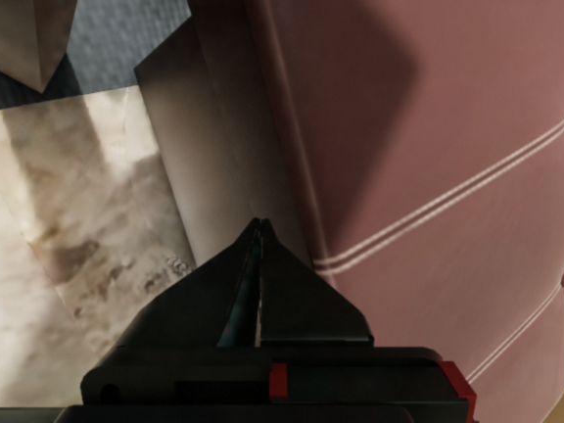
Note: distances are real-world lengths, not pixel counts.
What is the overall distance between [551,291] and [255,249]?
273mm

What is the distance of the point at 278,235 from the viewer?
175 millimetres

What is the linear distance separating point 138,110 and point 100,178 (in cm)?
9.4

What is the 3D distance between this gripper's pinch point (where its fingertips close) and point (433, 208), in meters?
0.093

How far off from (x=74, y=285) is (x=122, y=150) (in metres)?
0.170

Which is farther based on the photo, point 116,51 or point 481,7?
point 116,51

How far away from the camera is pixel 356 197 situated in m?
0.151

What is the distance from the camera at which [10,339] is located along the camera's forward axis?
1.303 feet

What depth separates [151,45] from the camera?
1.397ft

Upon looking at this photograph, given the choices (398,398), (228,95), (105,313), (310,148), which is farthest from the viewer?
(105,313)

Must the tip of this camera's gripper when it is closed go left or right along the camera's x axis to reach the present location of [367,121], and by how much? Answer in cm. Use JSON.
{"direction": "right", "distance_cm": 4.2}

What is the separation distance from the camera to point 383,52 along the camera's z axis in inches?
5.66

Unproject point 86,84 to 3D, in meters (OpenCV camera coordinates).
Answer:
(-0.216, -0.140, 0.396)

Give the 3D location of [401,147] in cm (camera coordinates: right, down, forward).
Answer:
(5.3, -2.8, 15.9)

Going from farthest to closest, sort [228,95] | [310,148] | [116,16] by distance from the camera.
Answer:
[116,16] > [228,95] > [310,148]

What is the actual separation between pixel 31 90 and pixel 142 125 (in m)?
0.114

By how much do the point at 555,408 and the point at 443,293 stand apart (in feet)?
0.997

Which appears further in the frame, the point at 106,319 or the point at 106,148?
the point at 106,319

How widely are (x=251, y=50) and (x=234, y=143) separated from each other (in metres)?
0.053

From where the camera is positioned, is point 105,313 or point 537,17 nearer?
point 537,17

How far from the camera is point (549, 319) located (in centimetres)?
28.2

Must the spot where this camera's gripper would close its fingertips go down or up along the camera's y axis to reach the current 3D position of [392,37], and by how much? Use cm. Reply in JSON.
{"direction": "up", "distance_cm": 8.5}

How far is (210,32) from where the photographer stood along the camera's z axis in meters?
0.150

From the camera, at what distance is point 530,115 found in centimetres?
21.0

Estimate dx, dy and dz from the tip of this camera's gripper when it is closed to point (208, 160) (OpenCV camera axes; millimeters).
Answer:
(-54, -59, 159)

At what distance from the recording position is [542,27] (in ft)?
0.655

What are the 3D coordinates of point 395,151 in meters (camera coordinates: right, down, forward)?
(0.049, -0.026, 0.157)
